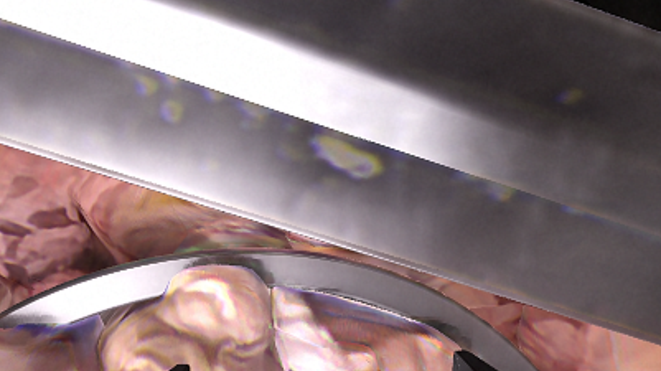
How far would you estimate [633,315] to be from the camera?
136 mm

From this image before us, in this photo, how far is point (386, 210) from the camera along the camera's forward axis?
0.392 ft

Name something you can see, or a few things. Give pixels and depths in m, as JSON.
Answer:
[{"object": "steel bowl", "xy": [73, 307], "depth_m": 0.176}]

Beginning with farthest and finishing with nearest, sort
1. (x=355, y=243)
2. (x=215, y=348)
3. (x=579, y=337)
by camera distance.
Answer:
(x=579, y=337) > (x=215, y=348) > (x=355, y=243)

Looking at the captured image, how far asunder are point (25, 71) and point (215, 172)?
5.0 centimetres

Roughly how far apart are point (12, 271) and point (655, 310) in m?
0.305

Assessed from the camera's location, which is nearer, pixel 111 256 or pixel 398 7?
pixel 398 7

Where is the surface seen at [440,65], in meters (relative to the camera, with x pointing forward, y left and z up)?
(0.102, -0.024, 0.027)

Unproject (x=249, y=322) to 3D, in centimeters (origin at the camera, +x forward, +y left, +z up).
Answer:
(17.6, 3.2, -5.2)

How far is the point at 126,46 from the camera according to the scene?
9.9 centimetres

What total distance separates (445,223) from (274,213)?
0.044 metres

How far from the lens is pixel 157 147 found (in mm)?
109

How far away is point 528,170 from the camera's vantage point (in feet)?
0.382

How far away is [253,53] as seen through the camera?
100 mm

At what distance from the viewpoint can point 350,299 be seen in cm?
19.8

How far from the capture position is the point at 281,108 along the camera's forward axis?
10.8 cm

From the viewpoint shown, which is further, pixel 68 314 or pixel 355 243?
pixel 68 314

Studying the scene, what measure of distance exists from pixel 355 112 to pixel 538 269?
0.066m
